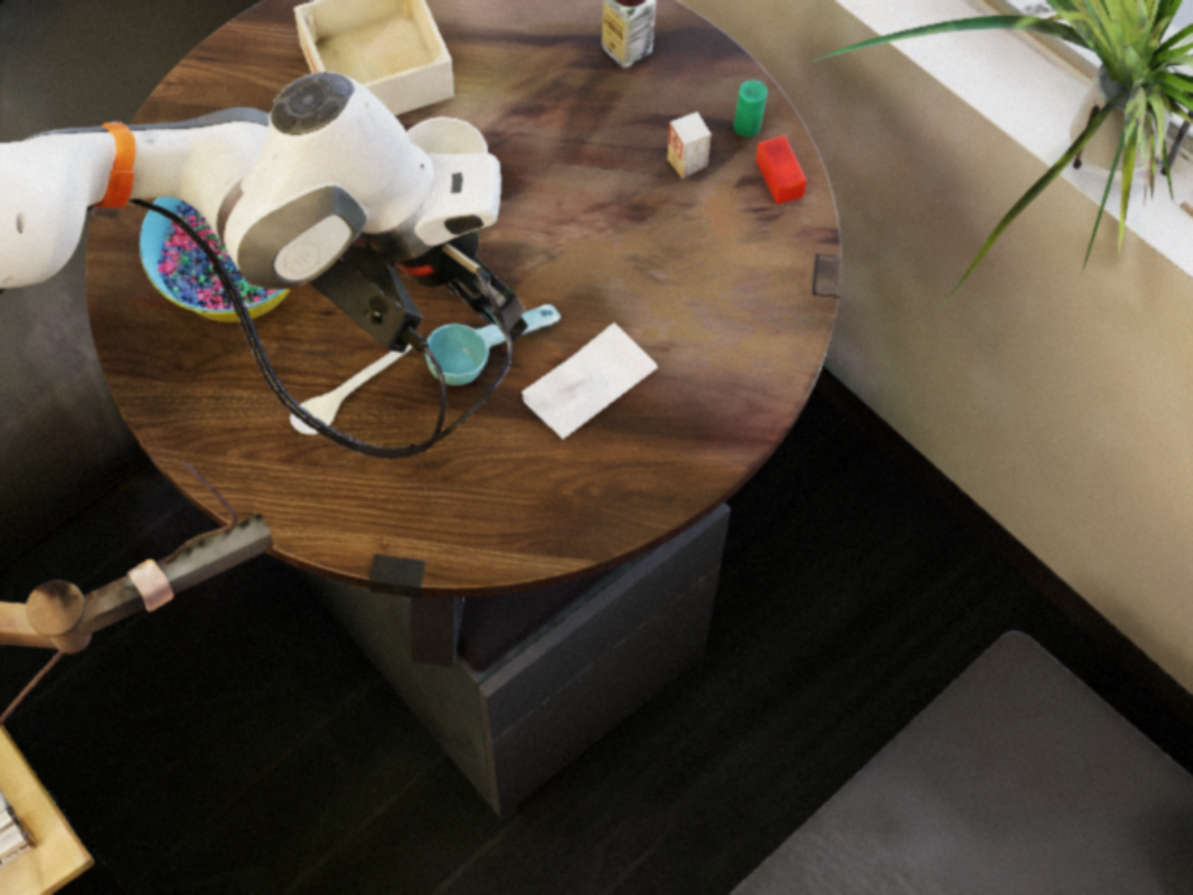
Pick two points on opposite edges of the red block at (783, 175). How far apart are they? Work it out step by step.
Real size: about 6.6 cm
Opposite edges: (767, 141), (795, 199)
Size in pixels = sqrt((795 - 767)^2 + (199 - 141)^2) = 64 px
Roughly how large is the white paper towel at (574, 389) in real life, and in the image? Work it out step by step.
Real size: about 12.3 cm
Opposite edges: (540, 416), (636, 344)
Size in pixels = sqrt((636 - 540)^2 + (416 - 344)^2) = 120 px
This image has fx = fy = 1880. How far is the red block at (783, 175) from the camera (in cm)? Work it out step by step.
Depth = focal length * real size / size in pixels = 1880 * 6.6 / 64 = 193.9 cm
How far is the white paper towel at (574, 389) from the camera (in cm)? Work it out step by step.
Depth = focal length * real size / size in pixels = 1880 * 12.3 / 120 = 192.7 cm
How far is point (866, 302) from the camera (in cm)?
268.6
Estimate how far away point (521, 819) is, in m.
2.70
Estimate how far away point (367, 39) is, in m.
2.03
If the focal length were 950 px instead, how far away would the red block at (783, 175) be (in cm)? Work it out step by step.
Depth = focal length * real size / size in pixels = 950 * 6.6 / 64 = 98.0 cm
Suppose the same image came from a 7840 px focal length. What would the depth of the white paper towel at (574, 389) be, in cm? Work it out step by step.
Depth = focal length * real size / size in pixels = 7840 * 12.3 / 120 = 803.6 cm
